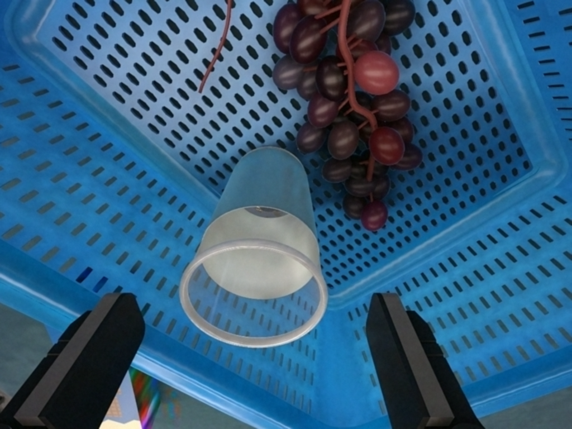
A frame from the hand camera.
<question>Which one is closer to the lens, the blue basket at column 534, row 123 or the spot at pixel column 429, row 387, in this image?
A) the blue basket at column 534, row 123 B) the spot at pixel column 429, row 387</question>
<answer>B</answer>
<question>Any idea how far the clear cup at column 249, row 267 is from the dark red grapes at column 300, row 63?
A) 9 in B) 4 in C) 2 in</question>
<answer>B</answer>
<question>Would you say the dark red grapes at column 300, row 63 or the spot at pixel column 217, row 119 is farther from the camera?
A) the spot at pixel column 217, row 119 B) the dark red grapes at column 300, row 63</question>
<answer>A</answer>
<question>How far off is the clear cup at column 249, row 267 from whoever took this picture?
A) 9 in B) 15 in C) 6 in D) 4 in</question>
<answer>C</answer>
